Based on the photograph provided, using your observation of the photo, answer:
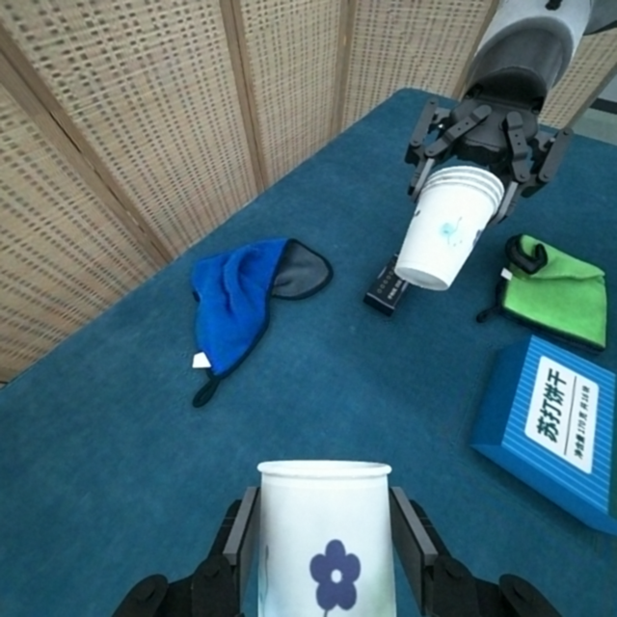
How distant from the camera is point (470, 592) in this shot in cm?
7.3

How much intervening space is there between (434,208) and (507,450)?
10.19 inches

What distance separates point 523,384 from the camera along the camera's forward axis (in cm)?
27.5

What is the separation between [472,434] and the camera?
0.297 metres

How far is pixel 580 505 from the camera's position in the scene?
0.235 m

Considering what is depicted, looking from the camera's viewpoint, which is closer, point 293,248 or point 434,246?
point 434,246

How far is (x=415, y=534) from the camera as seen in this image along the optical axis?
9.4 cm

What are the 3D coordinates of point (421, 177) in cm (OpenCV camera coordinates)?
(11.3, -13.0, 23.3)

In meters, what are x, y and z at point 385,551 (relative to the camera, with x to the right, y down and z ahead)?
(0.032, 0.100, 0.096)

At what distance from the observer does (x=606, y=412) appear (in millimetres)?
261

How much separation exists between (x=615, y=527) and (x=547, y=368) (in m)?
0.150

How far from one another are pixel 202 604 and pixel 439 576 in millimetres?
76

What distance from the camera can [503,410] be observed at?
27.2 cm

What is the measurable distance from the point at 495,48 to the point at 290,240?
325 millimetres

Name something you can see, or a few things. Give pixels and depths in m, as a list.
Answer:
- green cloth [549,274]: 0.397 m
- paper cup [442,202]: 0.207 m

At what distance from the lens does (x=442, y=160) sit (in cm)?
25.4

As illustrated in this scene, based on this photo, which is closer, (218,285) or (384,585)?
(384,585)

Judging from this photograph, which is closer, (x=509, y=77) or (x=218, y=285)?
(x=509, y=77)
